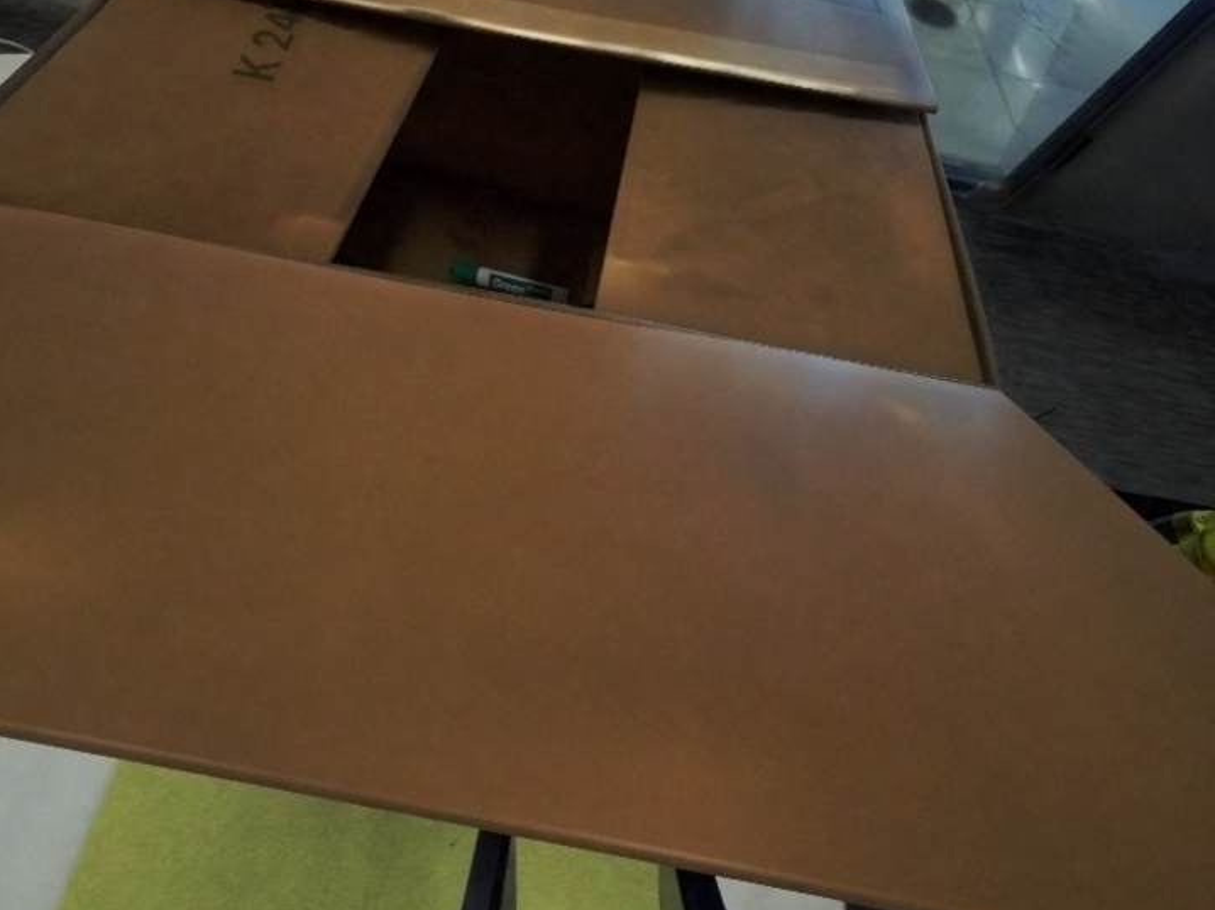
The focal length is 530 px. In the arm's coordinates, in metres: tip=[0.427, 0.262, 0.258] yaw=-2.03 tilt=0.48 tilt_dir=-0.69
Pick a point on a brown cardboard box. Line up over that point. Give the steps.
Brown cardboard box: at (324, 71)
Where the gripper would land: (519, 719)
Error right in the picture ≈ -0.132 m
Error up in the picture ≈ 0.325 m
Picture right, in the arm's axes = (cos(yaw), sin(yaw)) = (cos(-2.03), sin(-2.03)) = (-0.443, -0.896)
Picture up, in the arm's axes = (-sin(yaw), cos(yaw)) = (0.896, -0.443)
Move = error right × picture right + error up × picture up = -0.132 × (-0.443, -0.896) + 0.325 × (0.896, -0.443) = (0.350, -0.026) m
Goal = tip + move = (0.427, 0.262) + (0.350, -0.026) = (0.777, 0.236) m
Distance to move = √(0.350² + (-0.026)²) = 0.351 m
Lined up already (within 0.02 m)? 0.351 ≥ 0.02, so no
